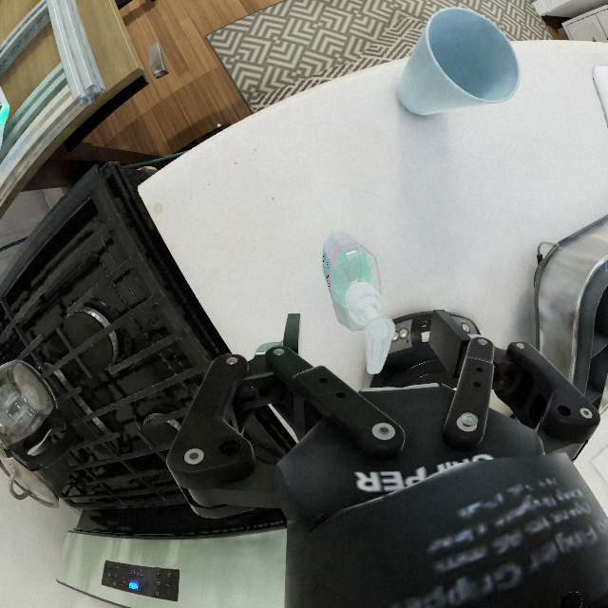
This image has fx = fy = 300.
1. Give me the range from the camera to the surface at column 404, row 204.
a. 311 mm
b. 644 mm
a
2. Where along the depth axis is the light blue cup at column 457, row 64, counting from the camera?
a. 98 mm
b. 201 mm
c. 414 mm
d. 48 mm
b
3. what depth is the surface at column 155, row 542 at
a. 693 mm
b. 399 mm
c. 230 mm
b
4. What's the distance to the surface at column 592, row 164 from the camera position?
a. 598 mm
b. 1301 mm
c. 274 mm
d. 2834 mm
c
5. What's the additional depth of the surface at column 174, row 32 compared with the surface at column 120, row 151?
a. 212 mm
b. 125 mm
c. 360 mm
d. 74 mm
a
